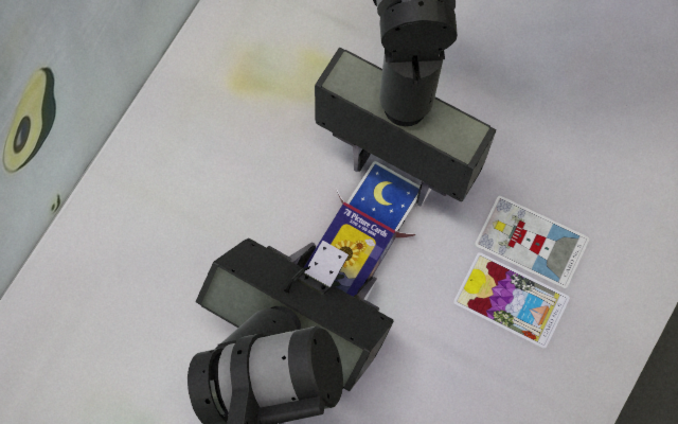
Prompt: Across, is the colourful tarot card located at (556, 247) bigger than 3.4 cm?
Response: Yes

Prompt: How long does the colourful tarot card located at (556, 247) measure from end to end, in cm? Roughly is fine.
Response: 10

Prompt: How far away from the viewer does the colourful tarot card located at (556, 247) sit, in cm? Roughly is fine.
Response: 119

